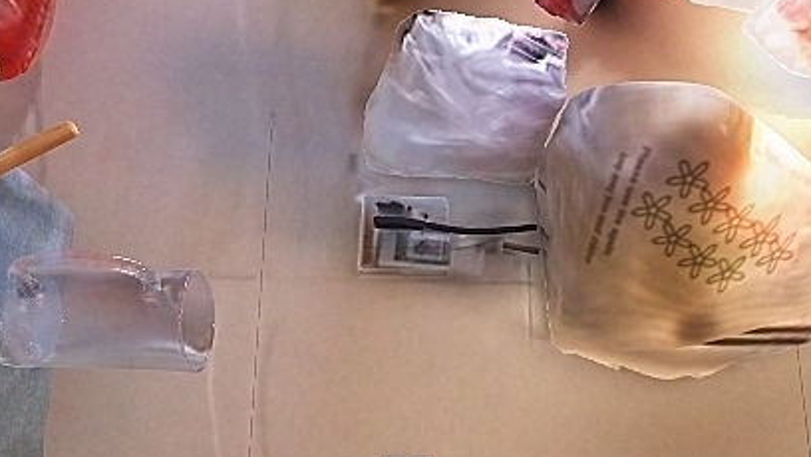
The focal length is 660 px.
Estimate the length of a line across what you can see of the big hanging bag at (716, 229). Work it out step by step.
Real size ≈ 27.4 cm
Endpoints: (633, 369), (774, 132)
Size in the image = sqrt((774 - 633)^2 + (369 - 132)^2) = 276 px
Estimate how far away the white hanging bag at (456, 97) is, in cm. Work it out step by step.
Real size ≈ 19.6 cm
Endpoints: (375, 87), (560, 110)
Size in the image = sqrt((560 - 375)^2 + (110 - 87)^2) = 186 px
Distance from the camera = focal length * real size / size in the image = 660 * 19.6 / 186 = 69.5 cm
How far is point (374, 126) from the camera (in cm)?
73.0
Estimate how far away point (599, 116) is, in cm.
60.5
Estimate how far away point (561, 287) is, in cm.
70.7
